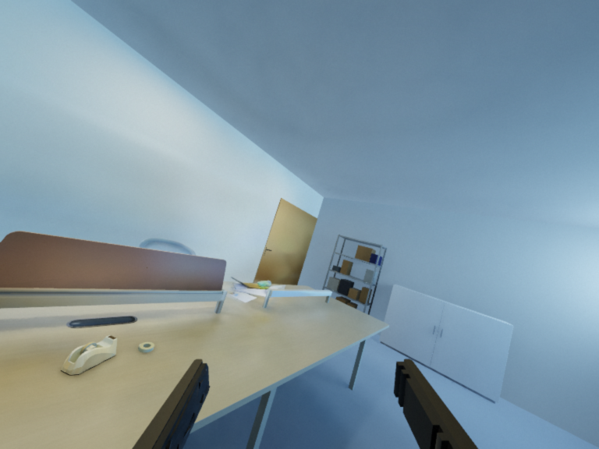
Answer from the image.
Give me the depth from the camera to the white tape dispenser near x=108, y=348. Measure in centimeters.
63.3cm
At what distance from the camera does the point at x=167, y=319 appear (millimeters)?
958mm
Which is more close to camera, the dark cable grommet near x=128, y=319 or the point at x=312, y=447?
The dark cable grommet near x=128, y=319
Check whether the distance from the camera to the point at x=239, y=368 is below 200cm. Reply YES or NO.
YES
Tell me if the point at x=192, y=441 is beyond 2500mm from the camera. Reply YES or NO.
NO
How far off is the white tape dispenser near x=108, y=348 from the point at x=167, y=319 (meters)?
0.333m
